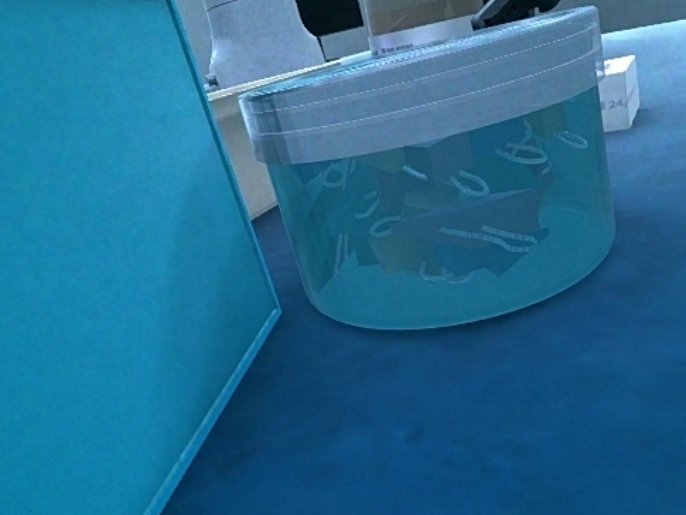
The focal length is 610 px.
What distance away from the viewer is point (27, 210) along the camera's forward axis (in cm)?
10.2

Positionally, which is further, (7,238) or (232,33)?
(232,33)

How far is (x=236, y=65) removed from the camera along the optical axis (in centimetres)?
74.1

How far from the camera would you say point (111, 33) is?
13.5 cm

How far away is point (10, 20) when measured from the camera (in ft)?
0.353

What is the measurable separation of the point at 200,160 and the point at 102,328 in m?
0.063

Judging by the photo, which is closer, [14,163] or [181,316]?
[14,163]

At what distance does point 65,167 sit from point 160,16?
0.064 meters

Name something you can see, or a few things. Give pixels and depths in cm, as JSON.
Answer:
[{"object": "clear round jar", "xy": [550, 187], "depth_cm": 13.9}]

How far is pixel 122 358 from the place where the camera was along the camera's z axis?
0.116 meters

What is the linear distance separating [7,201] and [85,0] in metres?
0.054

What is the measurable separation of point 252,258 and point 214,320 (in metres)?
0.034

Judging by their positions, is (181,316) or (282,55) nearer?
(181,316)

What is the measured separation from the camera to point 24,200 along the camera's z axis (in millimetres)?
102

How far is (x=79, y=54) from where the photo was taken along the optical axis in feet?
0.405

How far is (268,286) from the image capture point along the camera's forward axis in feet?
0.610

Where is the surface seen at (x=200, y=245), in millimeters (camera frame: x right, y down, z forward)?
(-35, -3, 153)

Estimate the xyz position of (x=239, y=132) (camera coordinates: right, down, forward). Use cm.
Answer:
(-5.0, -6.1, 30.2)
